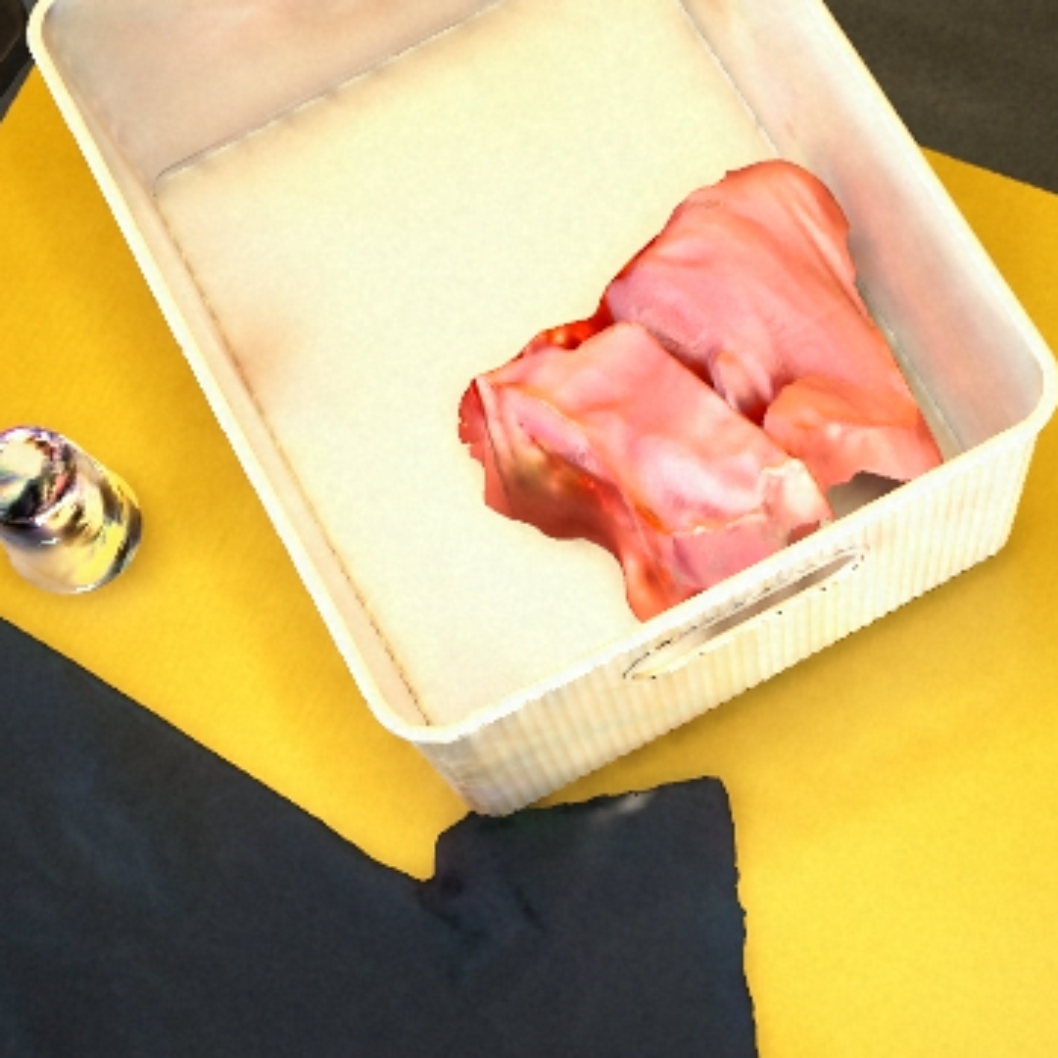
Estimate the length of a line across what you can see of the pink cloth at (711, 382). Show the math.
True size ≈ 18.7 cm
Edge pixels: (485, 504), (863, 302)
Size in pixels = √((863 - 485)² + (504 - 302)²) = 429 px
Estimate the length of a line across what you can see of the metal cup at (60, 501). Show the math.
True size ≈ 5.8 cm
Edge pixels: (7, 555), (99, 463)
Size in pixels = √((99 - 7)² + (555 - 463)²) = 130 px
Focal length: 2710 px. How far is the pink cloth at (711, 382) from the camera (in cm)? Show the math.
Depth = focal length × true size / size in pixels = 2710 × 18.7 / 429 = 118.1 cm
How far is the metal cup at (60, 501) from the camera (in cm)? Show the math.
Depth = focal length × true size / size in pixels = 2710 × 5.8 / 130 = 120.9 cm
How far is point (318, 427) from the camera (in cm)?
123.6
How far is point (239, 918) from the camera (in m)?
1.16
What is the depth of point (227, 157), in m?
1.29
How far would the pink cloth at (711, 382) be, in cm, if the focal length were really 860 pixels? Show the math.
Depth = focal length × true size / size in pixels = 860 × 18.7 / 429 = 37.5 cm
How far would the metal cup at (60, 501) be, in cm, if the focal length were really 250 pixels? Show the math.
Depth = focal length × true size / size in pixels = 250 × 5.8 / 130 = 11.2 cm
